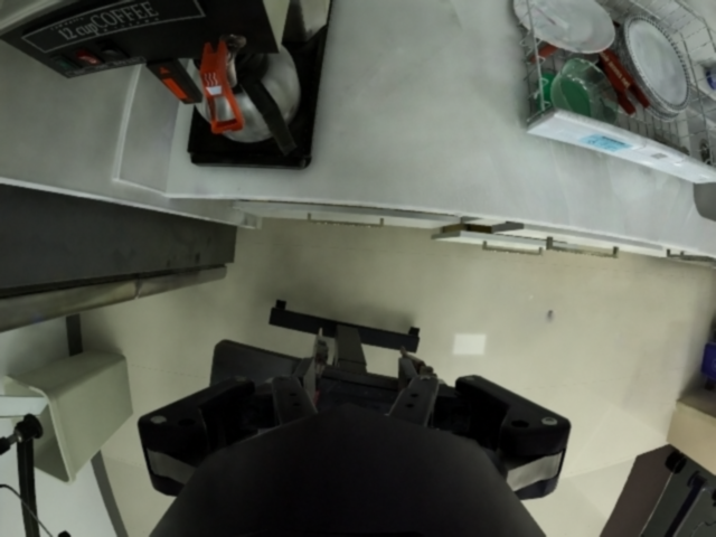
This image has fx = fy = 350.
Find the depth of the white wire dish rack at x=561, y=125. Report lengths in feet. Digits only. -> 1.5
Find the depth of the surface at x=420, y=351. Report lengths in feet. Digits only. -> 4.8
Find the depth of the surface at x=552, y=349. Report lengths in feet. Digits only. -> 4.9
